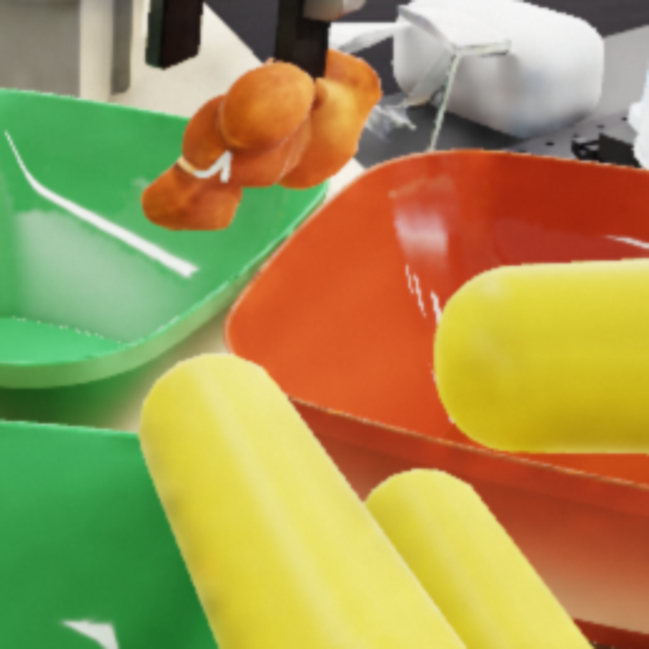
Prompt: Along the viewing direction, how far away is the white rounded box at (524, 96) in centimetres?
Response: 107.6 cm or so.

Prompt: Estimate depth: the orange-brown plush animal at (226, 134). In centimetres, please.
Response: I'd say 43.8 cm.

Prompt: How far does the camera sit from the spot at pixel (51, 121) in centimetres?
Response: Looks like 61.8 cm.

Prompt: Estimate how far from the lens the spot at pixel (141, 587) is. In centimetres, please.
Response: 39.9 cm from the camera.

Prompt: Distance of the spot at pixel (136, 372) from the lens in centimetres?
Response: Approximately 44.6 cm.

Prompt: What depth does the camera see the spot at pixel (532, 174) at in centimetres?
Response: About 56.8 cm.

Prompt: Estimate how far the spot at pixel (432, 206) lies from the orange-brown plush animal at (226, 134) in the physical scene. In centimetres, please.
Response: roughly 14.9 cm

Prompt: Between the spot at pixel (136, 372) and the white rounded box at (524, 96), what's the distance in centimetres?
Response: roughly 68.0 cm

